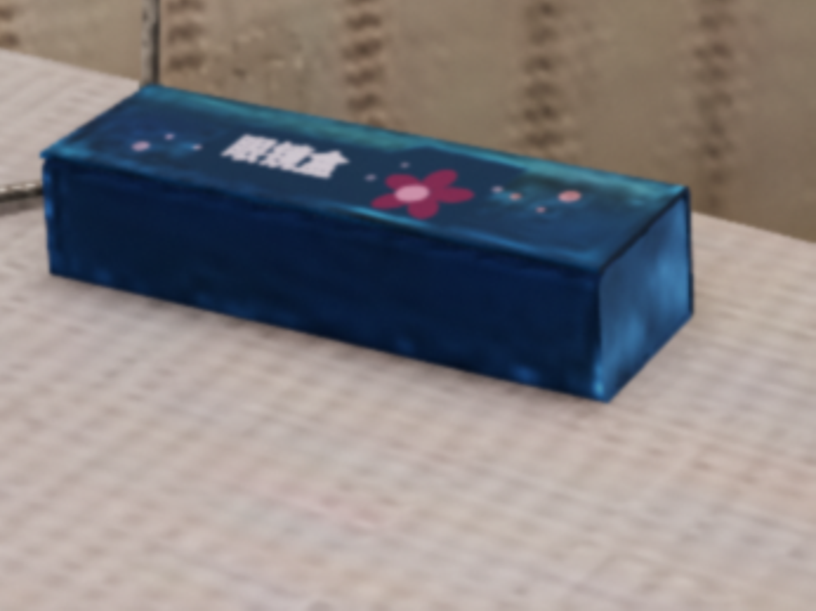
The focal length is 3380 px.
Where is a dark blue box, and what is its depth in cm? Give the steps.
Position in the image: (258, 178)
Edge pixels: (42, 178), (693, 303)
Size in pixels = sqrt((693 - 42)^2 + (303 - 178)^2) = 663 px
Actual size ≈ 17.7 cm
Distance from the camera = focal length * actual size / size in pixels = 3380 * 17.7 / 663 = 90.2 cm
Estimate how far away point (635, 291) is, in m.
0.858
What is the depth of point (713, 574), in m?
0.768
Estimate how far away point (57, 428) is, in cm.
84.5
